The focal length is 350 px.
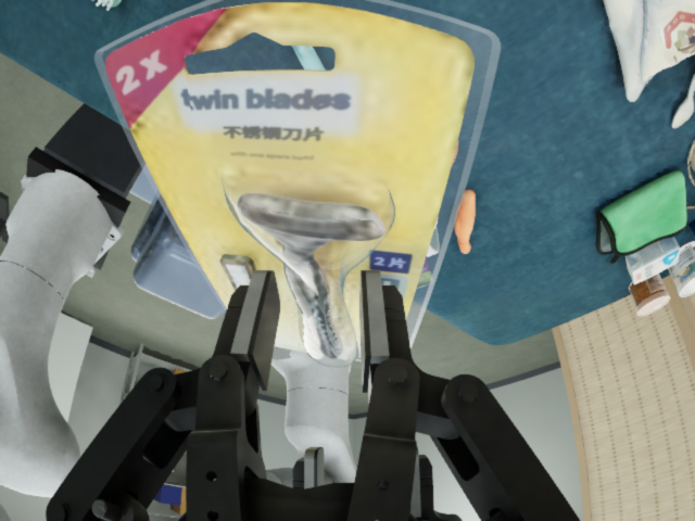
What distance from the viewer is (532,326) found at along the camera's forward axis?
2.372 feet

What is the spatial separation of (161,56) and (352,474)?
0.604 meters

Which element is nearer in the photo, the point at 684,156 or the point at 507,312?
the point at 684,156

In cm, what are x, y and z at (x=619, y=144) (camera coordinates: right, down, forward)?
(33.3, -14.2, 31.9)

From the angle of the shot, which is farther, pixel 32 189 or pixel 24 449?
pixel 32 189

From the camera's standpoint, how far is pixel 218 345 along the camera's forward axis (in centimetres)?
9.8

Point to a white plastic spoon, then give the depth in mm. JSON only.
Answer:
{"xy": [683, 111], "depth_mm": 251}

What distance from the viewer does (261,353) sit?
101 mm

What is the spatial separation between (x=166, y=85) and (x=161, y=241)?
18.68 inches

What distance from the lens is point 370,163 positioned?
8.8 cm

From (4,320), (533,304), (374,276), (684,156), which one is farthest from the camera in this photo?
(533,304)

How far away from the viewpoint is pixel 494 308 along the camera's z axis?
648mm

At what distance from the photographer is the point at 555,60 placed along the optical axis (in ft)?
0.830

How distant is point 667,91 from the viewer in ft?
0.806

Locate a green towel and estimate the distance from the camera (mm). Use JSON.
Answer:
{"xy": [668, 215], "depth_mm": 367}

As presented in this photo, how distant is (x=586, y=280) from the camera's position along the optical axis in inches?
22.27

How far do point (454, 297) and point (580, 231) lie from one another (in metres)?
0.254

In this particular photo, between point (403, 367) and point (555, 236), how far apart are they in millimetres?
486

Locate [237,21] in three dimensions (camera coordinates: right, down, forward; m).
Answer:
(-0.024, -0.052, 0.060)
